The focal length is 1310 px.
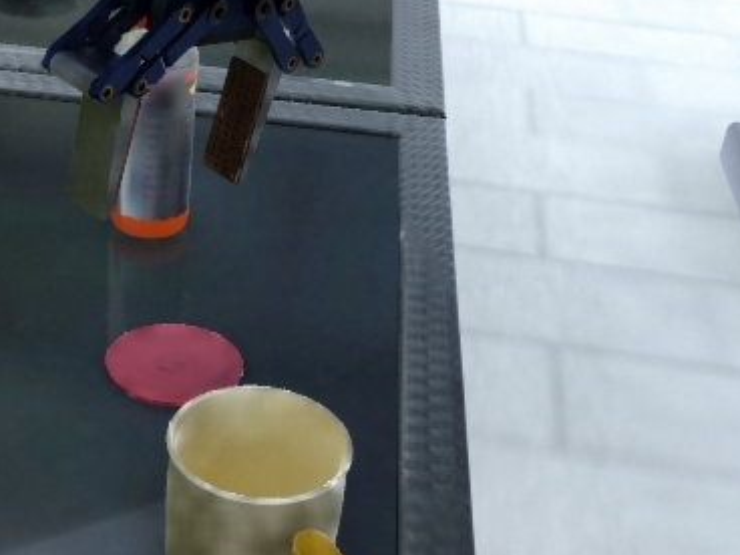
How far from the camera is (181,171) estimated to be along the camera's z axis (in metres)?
0.94

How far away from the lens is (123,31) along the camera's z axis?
1.660ft

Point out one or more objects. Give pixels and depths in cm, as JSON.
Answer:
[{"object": "red round coaster", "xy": [163, 368], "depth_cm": 81.6}, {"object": "beige mug", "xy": [262, 513], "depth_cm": 61.1}]

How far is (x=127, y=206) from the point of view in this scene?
94.6cm

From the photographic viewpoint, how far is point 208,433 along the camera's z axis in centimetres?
68.0

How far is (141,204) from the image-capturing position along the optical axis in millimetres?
942

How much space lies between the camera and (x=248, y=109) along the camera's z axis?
1.871ft

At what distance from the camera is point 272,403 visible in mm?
683

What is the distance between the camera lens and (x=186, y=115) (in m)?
0.92
